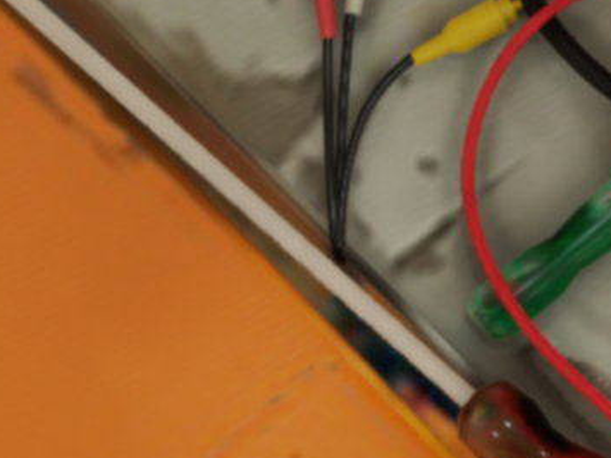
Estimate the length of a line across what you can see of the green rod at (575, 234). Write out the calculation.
Physical span ~ 1.4 cm
Endpoints: (564, 220), (597, 259)
Span in pixels = sqrt((597 - 564)**2 + (259 - 220)**2) = 51 px
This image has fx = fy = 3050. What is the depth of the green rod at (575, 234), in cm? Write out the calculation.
Depth = focal length * physical span / span in pixels = 3050 * 1.4 / 51 = 83.7 cm
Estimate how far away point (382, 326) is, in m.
0.866
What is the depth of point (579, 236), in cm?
85.9
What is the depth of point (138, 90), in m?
0.882
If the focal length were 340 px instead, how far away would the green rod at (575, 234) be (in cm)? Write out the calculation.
Depth = focal length * physical span / span in pixels = 340 * 1.4 / 51 = 9.3 cm
